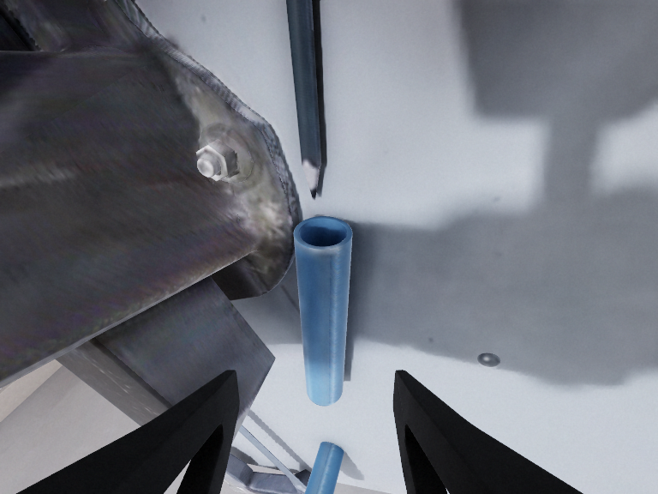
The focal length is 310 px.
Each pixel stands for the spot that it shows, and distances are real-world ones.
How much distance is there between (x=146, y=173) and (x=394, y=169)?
78mm

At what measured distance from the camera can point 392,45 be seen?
0.086 metres

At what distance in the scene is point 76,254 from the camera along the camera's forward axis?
0.251 ft

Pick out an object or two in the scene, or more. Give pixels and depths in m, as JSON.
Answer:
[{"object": "dark blue pencil", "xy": [301, 65], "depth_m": 0.089}]

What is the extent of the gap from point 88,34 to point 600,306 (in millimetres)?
189

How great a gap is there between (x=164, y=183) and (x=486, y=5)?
10.1 cm

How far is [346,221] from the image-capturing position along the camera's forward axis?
126mm

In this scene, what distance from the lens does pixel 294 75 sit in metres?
0.092

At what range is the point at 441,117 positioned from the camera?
9.3 cm

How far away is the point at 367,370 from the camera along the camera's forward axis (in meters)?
0.184

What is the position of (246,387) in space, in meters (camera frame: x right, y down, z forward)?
(-0.035, 0.059, 0.132)

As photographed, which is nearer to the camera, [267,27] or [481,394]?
[267,27]

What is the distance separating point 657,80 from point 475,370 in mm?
128

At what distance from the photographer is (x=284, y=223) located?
0.125 metres

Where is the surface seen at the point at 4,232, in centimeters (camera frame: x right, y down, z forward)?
(-6.9, -0.3, 6.7)

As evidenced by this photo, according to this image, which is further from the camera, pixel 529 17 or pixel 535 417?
pixel 535 417

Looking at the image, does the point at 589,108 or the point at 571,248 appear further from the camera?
the point at 571,248

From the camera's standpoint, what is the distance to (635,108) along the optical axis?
78 millimetres
